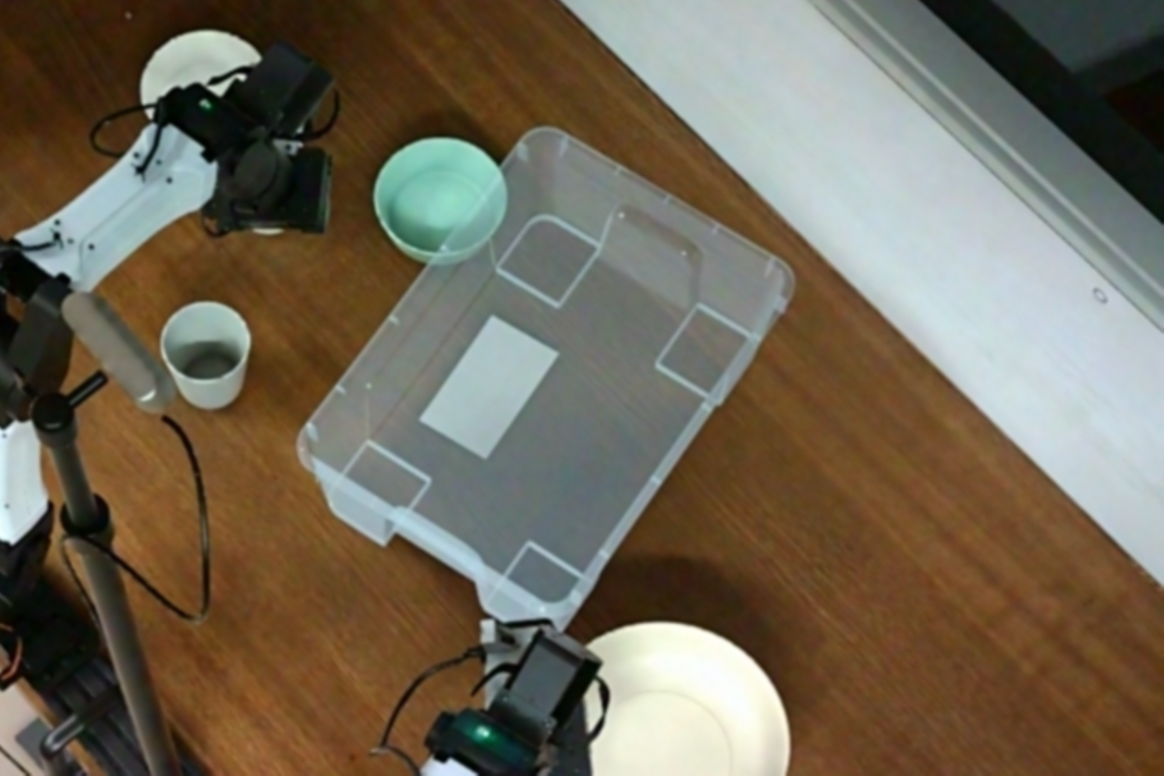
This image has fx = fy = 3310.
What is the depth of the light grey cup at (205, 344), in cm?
302.4
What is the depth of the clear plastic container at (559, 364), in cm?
287.1
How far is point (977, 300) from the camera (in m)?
2.80
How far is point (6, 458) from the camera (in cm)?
259.6
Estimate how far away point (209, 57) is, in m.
3.08
